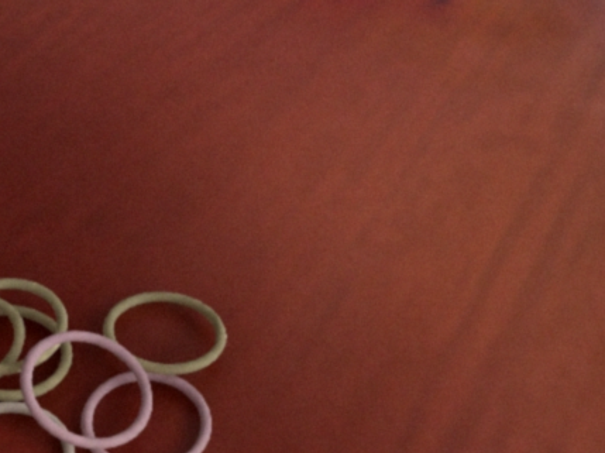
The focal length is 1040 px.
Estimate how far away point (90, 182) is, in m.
0.20
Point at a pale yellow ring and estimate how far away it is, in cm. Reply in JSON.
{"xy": [220, 342], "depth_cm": 17.0}
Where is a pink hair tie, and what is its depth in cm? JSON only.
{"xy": [59, 433], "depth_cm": 15.1}
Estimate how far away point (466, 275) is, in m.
0.19
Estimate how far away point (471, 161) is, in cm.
21.9
